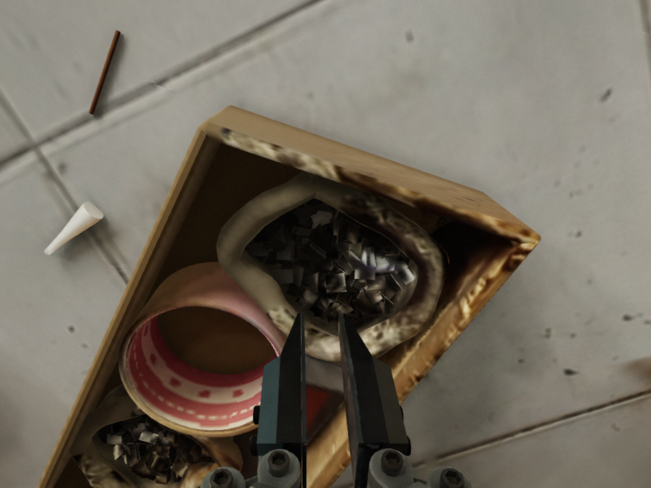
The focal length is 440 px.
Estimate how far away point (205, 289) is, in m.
0.218
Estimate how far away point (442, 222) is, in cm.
24.1
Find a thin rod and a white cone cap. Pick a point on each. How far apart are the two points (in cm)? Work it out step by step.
Thin rod: pixel (92, 111), depth ≈ 22.4 cm
White cone cap: pixel (85, 213), depth ≈ 23.7 cm
Gap in the image plane ≈ 5.2 cm
Depth gap = 23.7 - 22.4 = 1.3 cm
Distance = sqrt(gap in the image plane^2 + depth gap^2) = sqrt(5.2^2 + 1.3^2) = 5.4 cm
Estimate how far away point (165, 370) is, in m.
0.260
